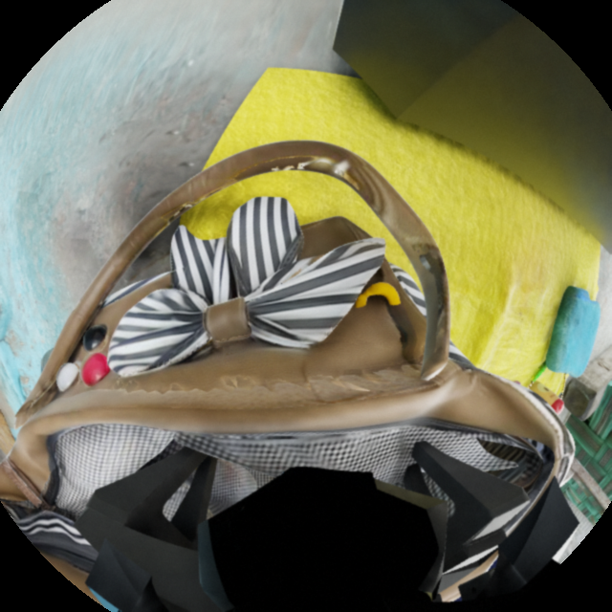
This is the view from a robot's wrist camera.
Can you tell how far the blue towel at (569, 333) is from the camera (centimetres)? Return JSON. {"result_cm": 22.4}
depth of the spot at pixel (572, 341)
(Unit: centimetres) Return JSON. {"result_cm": 22.6}
Estimate depth: the spot at pixel (163, 123). (Unit: centimetres) Return JSON. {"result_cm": 16.8}
